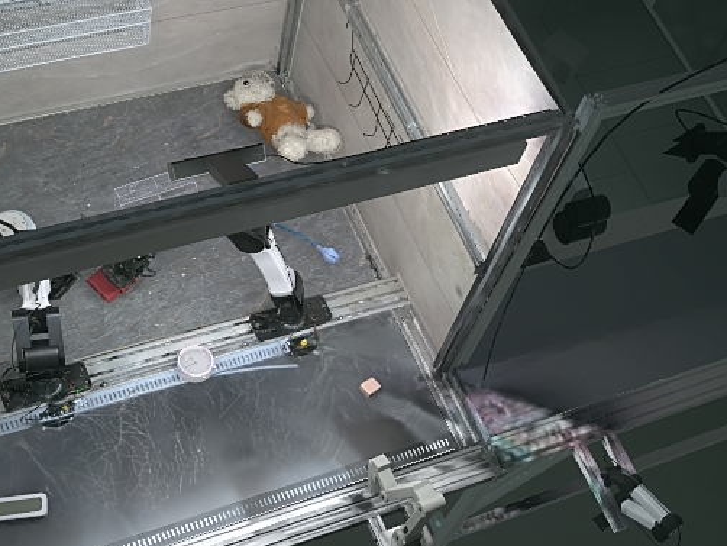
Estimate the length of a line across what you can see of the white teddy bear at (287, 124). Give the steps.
Actual size ≈ 29.3 cm
Opposite edges: (236, 83), (323, 153)
Apparent size = √((323 − 236)² + (153 − 83)²) = 112 px
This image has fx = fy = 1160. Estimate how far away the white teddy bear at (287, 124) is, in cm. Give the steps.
Depth = focal length × actual size / apparent size = 1160 × 29.3 / 112 = 303.5 cm
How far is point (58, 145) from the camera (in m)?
2.985
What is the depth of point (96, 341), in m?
2.765
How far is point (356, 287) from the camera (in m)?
2.977
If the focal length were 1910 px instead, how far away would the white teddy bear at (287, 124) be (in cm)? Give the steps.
Depth = focal length × actual size / apparent size = 1910 × 29.3 / 112 = 499.7 cm
